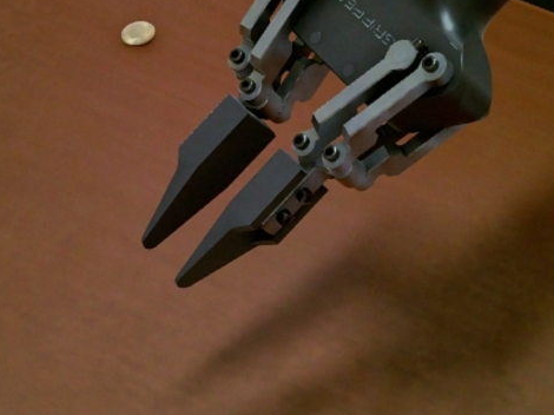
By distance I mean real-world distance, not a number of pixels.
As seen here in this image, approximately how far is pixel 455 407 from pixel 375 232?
0.318 feet

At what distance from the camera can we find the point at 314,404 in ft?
2.80

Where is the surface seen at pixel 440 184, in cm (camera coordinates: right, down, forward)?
(6.7, -0.9, 94.3)

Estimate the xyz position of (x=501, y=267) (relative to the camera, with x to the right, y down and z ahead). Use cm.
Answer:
(8.9, 2.3, 90.8)

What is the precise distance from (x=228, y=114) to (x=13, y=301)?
14.5cm

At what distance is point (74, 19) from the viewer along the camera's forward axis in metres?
1.02

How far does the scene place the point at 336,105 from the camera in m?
0.76

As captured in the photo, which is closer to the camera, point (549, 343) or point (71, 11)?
point (549, 343)

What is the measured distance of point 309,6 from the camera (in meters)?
0.79

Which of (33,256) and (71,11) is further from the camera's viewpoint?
(71,11)

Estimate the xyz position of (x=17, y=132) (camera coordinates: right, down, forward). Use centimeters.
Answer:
(-10.9, -3.1, 96.1)

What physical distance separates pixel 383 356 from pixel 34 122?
0.19 meters

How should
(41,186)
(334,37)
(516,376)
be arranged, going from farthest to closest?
(41,186), (516,376), (334,37)

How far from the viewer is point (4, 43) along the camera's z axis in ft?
3.29

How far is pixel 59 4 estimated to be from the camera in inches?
40.35

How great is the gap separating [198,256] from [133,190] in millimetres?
158

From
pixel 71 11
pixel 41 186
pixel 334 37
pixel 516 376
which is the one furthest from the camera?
pixel 71 11

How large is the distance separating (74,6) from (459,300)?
0.794ft

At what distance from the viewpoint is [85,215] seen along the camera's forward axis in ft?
3.03

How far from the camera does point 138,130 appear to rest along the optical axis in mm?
963

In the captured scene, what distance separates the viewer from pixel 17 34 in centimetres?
100.8

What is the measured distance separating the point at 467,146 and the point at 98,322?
0.596 feet

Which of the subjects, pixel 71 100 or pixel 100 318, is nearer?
pixel 100 318
